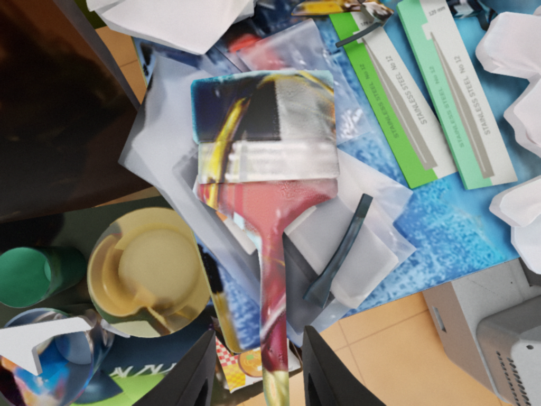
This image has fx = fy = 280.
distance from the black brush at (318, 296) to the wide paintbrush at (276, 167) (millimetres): 98
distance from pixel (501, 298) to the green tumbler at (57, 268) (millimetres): 966
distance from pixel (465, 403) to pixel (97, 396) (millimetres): 1114
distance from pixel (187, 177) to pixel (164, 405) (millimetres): 179
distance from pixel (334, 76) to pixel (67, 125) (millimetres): 265
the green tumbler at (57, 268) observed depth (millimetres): 420
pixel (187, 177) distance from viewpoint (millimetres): 223
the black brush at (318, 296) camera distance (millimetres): 201
